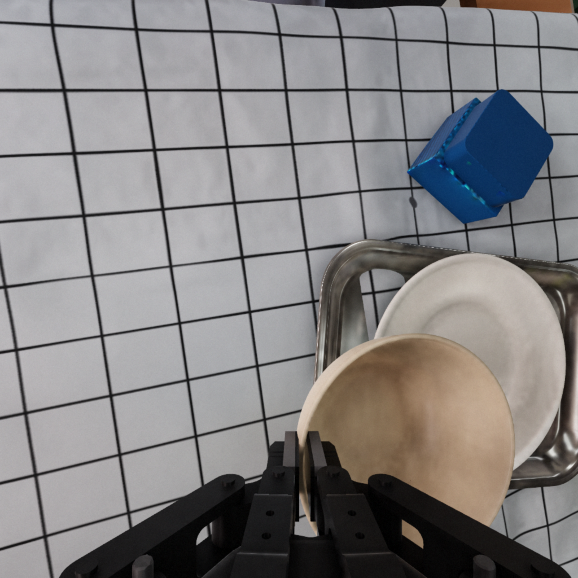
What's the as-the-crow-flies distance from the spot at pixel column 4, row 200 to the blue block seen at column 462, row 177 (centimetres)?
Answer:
approximately 29.8 centimetres
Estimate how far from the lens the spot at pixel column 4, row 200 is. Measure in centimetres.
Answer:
approximately 20.5 centimetres
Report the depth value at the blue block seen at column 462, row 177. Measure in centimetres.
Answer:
approximately 24.4 centimetres
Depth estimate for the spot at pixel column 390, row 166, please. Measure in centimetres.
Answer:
approximately 26.9 centimetres
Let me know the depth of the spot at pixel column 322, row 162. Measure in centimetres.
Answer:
approximately 25.6 centimetres
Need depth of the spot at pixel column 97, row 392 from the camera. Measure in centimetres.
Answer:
approximately 21.8 centimetres
